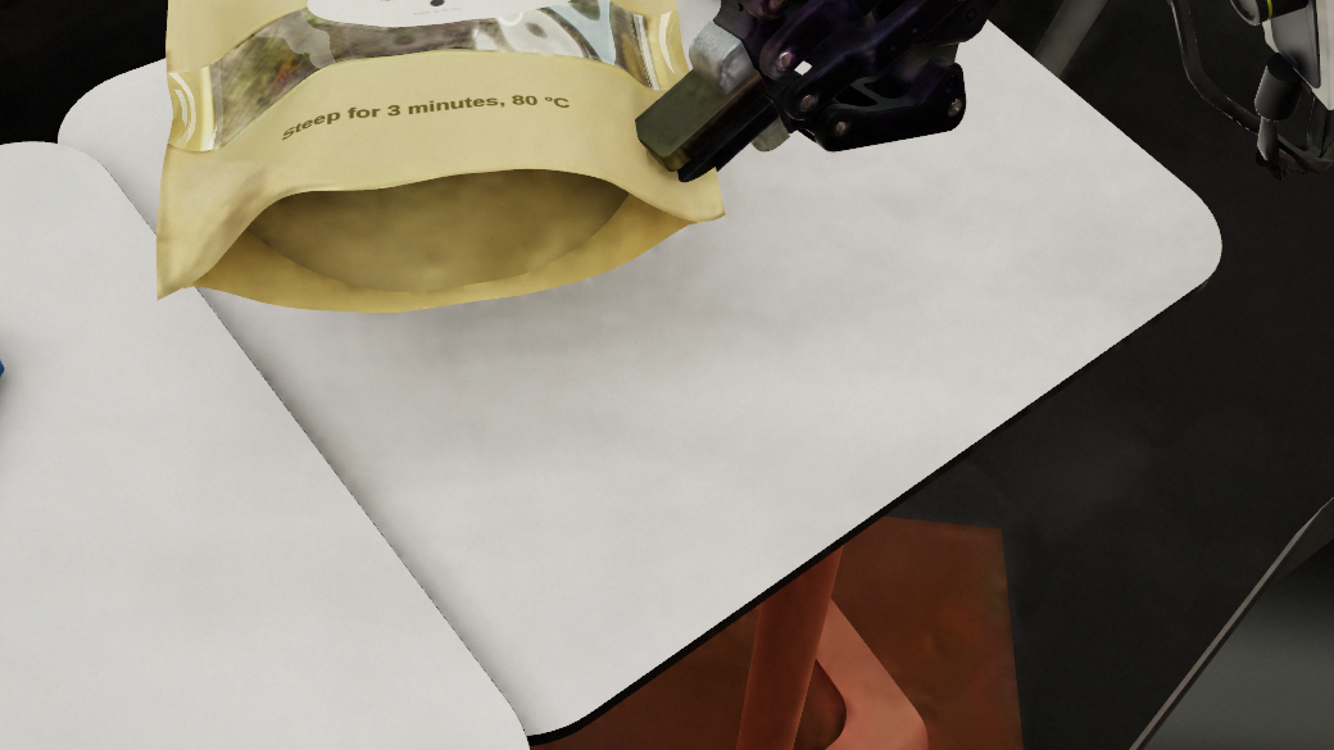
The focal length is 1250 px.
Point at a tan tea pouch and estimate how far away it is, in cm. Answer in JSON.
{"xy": [426, 91], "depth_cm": 34.7}
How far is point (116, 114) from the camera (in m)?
0.55
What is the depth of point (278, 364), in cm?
47.3
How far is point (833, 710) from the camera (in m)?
1.04
